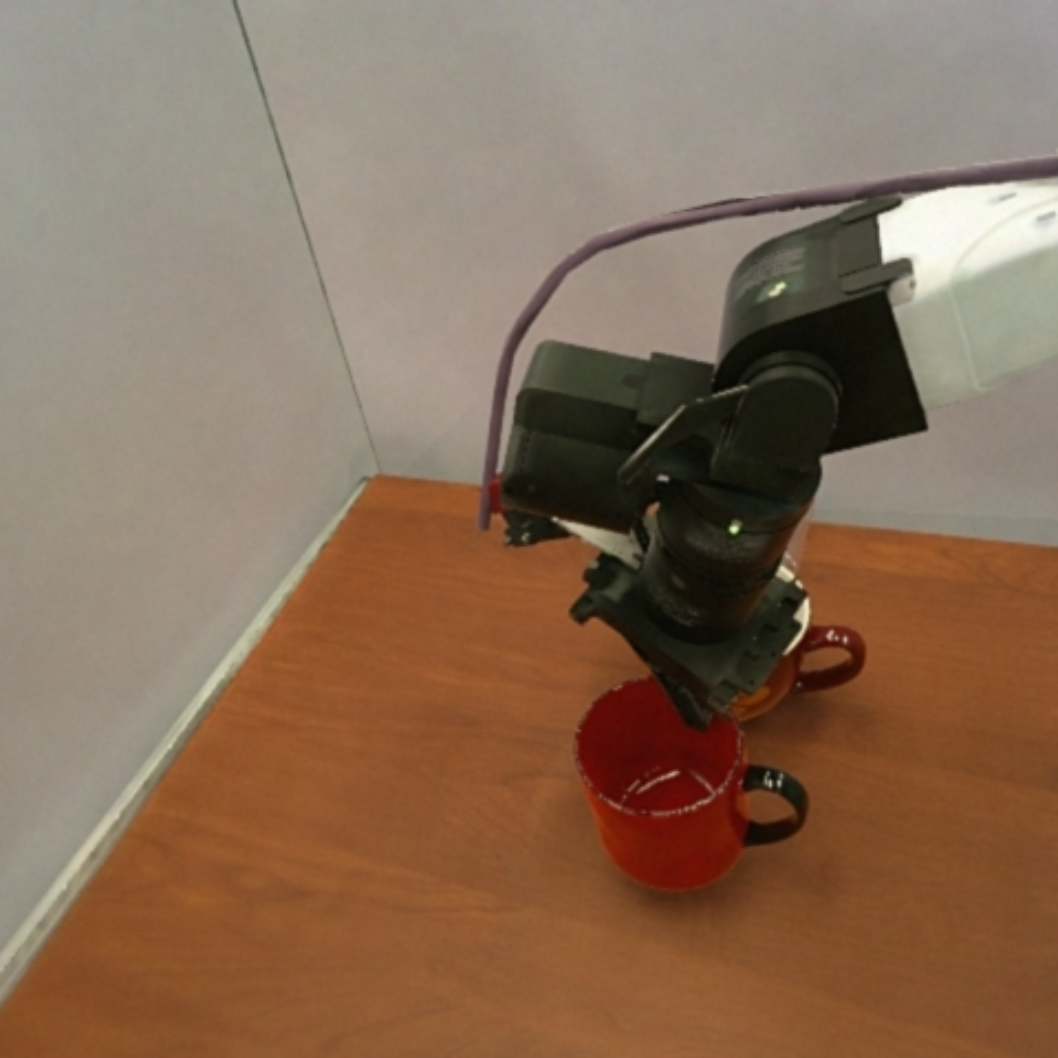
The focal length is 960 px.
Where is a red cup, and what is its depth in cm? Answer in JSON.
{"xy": [633, 763], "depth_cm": 57.9}
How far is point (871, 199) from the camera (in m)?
0.344
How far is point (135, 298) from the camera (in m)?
0.685
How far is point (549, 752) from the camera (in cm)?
65.0
